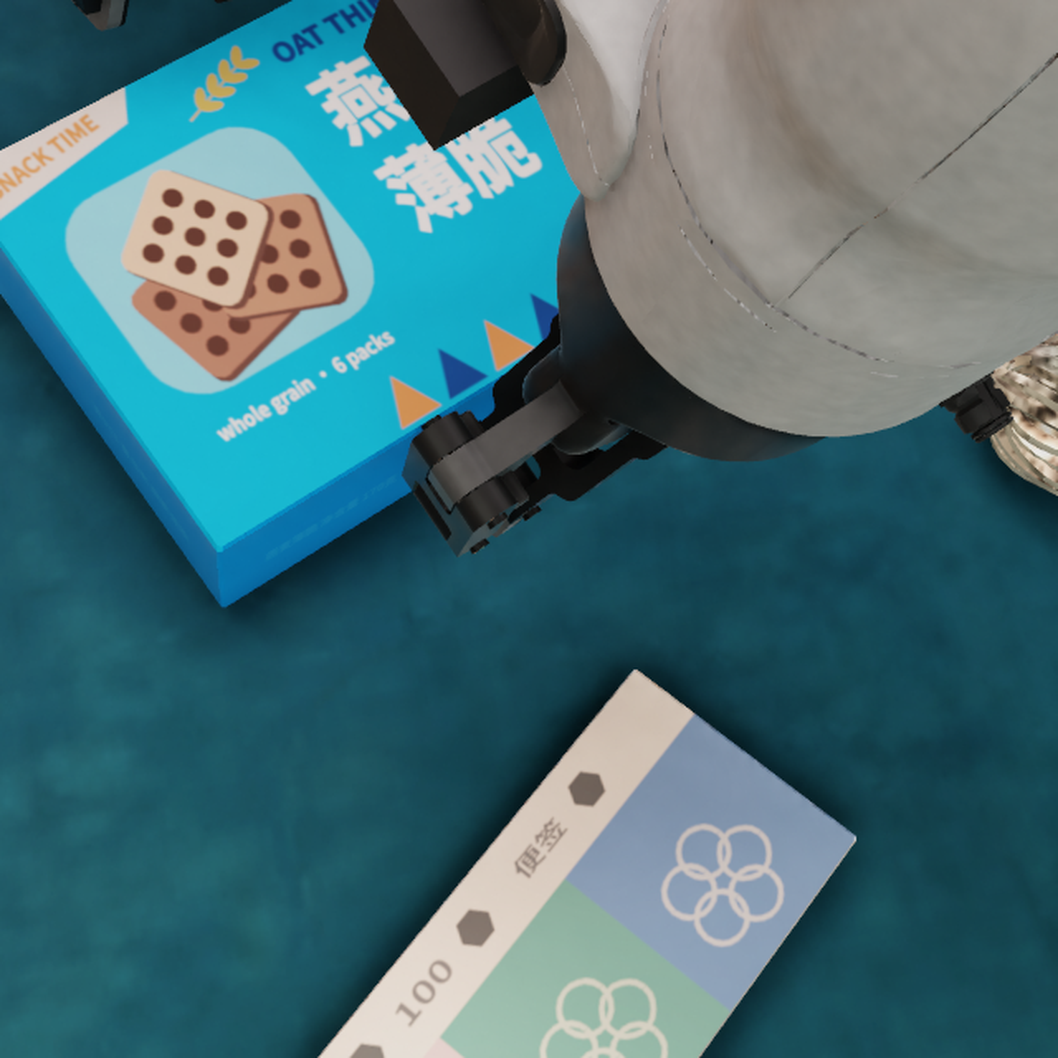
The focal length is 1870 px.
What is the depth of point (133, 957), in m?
0.499
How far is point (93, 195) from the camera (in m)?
0.534
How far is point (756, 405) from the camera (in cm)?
33.4
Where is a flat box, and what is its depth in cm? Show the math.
Location: (632, 848)
Edge pixels: (479, 859), (707, 1044)
Apparent size = sqrt((707 - 479)^2 + (1044 - 859)^2) = 294 px
True size ≈ 7.7 cm
Distance from the camera = focal length * true size / apparent size = 1870 * 7.7 / 294 = 49.0 cm
